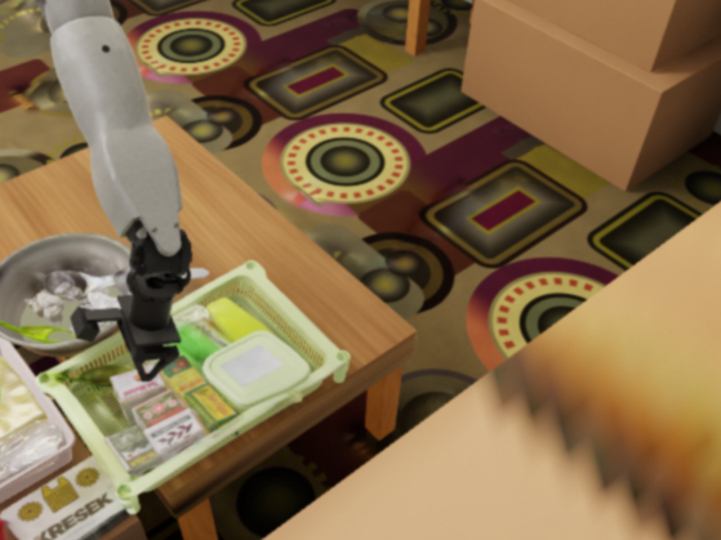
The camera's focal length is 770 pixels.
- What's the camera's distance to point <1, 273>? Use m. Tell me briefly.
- About 1.31m.
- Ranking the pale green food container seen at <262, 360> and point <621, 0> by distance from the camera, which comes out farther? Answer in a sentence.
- That's point <621, 0>.
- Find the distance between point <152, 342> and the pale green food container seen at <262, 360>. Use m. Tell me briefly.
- 0.21m
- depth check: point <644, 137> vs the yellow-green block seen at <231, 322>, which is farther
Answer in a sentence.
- Point <644, 137> is the farther one.
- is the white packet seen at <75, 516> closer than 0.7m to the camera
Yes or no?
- no
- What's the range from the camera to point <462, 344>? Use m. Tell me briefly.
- Around 1.74m.
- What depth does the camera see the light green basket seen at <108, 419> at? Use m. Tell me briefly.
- 1.20m or so.
